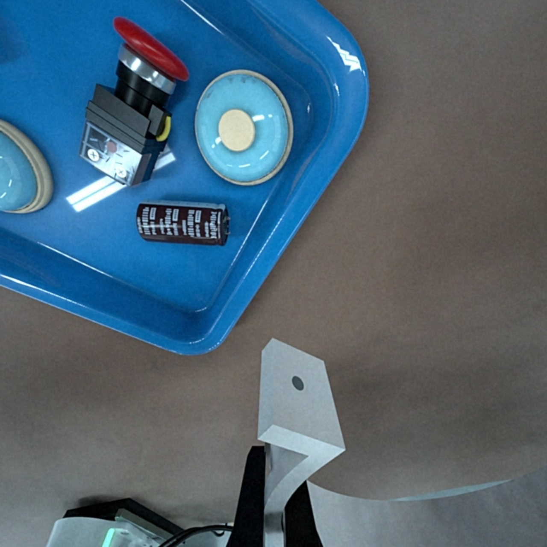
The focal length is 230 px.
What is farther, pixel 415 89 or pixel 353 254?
pixel 353 254

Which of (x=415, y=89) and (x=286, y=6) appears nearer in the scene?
(x=286, y=6)

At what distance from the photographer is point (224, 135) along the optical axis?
0.431ft

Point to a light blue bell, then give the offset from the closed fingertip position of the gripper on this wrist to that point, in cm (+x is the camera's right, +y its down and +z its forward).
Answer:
(249, 103), offset (-1.4, -18.0, 3.0)

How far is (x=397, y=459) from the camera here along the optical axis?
1.282 feet

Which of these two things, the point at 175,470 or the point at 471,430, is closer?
the point at 471,430

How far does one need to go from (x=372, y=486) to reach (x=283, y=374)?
0.563 m

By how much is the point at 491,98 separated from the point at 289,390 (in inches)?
9.05

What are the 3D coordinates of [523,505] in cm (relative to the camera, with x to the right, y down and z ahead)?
(13.1, 12.2, 12.1)

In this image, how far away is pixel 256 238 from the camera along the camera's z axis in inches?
7.35

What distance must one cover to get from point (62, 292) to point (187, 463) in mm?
381

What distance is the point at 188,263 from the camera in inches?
8.44

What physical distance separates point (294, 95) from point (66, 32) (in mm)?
144

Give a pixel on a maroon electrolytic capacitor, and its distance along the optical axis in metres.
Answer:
[178, 220], 0.163 metres

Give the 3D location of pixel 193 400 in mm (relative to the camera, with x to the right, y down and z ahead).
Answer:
(-111, 176, 318)

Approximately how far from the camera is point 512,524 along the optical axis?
120mm

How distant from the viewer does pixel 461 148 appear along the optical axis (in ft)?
0.564

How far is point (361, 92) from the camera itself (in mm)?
126

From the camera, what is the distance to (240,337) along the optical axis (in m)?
0.263
